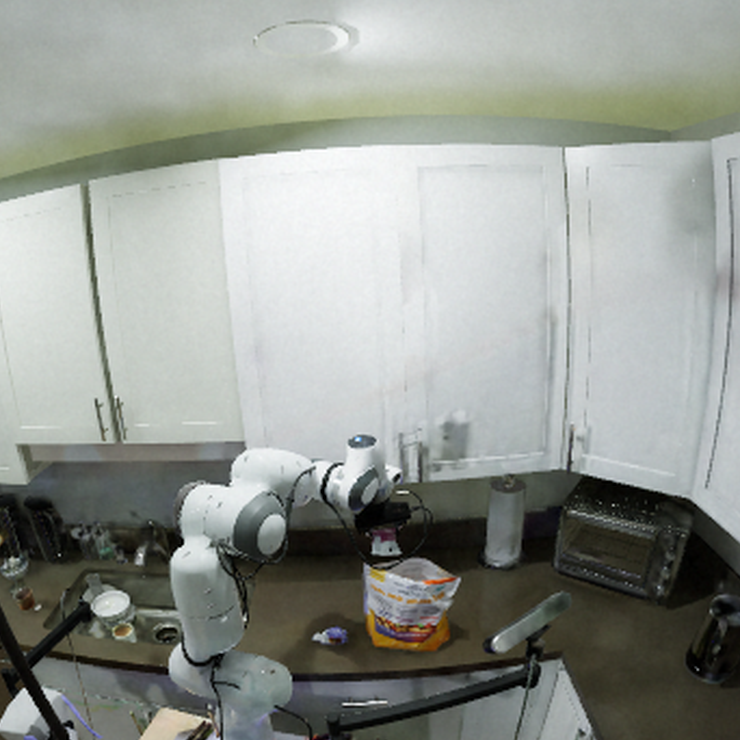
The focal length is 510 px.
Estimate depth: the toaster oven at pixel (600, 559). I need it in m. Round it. It's roughly 1.5 m from the lens.
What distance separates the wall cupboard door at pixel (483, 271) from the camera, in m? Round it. 1.3 m from the camera.
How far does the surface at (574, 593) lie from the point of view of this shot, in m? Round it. 1.5 m, roughly.
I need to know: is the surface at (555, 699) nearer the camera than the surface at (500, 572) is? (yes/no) yes
